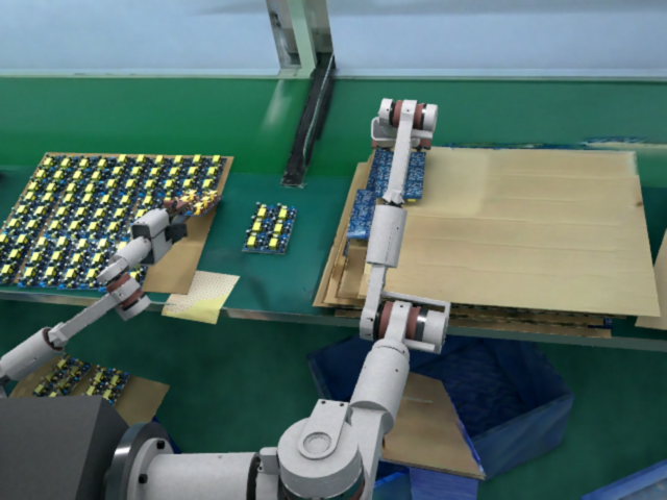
The picture puts the circuit panel at [105, 375] at a depth of 1.8 m.
The distance between the lens and the long black bracket at [301, 160] is 1.6 m.
Looking at point [479, 448] and the cardboard at [546, 318], the one further back is point [479, 448].
How much farther point [39, 99] is than point [583, 202] from the camera: 0.6 m.
Of point [566, 142] and point [108, 129], the camera is closer to point [566, 142].
The depth of point [649, 339] is 1.2 m.
